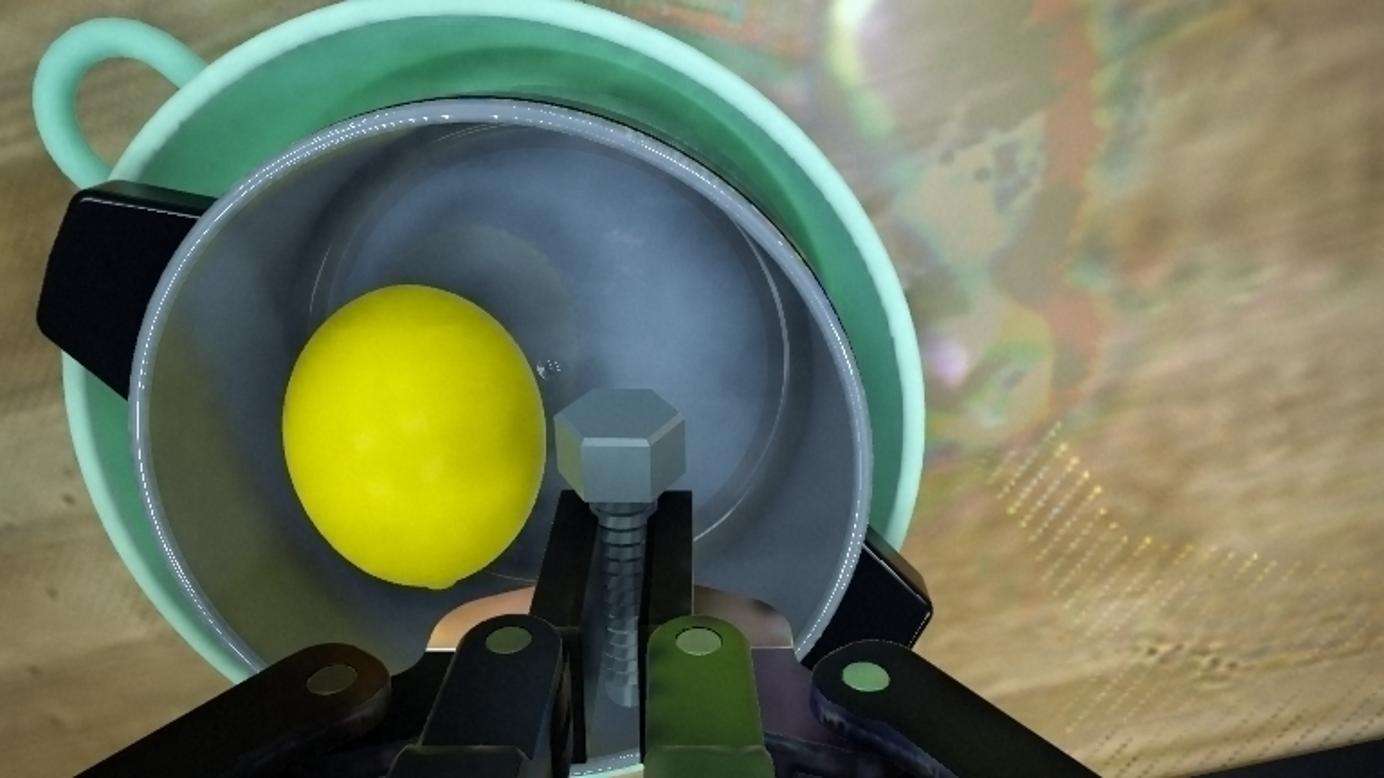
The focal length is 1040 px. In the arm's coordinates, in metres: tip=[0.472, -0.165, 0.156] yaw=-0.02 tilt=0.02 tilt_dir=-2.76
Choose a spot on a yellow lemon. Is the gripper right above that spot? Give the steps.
Yellow lemon: at (409, 373)
Where the gripper would land: (651, 384)
Offset right in the image ≈ -0.040 m
Offset up in the image ≈ 0.018 m
Image right, in the arm's axes = (cos(yaw), sin(yaw)) = (cos(-0.02), sin(-0.02)) = (1.000, -0.020)
Image up, in the arm's axes = (-sin(yaw), cos(yaw)) = (0.020, 1.000)
Move = offset right · image right + offset up · image up = -0.040 · (1.000, -0.020) + 0.018 · (0.020, 1.000) = (-0.040, 0.019) m
Target = tip + move = (0.472, -0.165) + (-0.040, 0.019) = (0.432, -0.146) m
Length of the move = √((-0.040)² + 0.019²) = 0.044 m
Lined up (within 0.02 m)? 0.044 ≥ 0.02, so no
